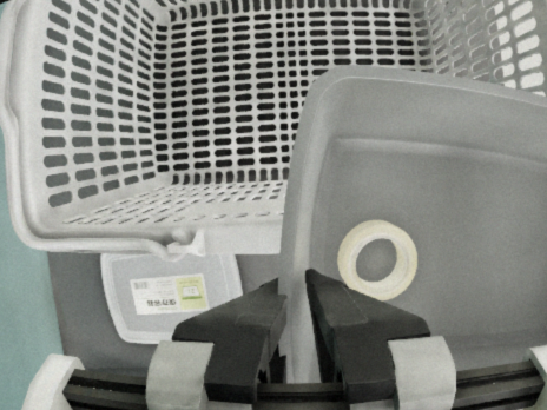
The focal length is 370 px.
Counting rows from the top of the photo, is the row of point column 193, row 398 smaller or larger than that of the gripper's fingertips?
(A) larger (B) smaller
(A) larger
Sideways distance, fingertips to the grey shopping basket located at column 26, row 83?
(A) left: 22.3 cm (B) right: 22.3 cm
(A) left: 22.3 cm
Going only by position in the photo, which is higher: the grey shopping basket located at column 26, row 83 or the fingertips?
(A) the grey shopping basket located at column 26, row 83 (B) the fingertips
(A) the grey shopping basket located at column 26, row 83
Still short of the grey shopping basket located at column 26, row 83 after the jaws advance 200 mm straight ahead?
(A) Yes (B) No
(B) No
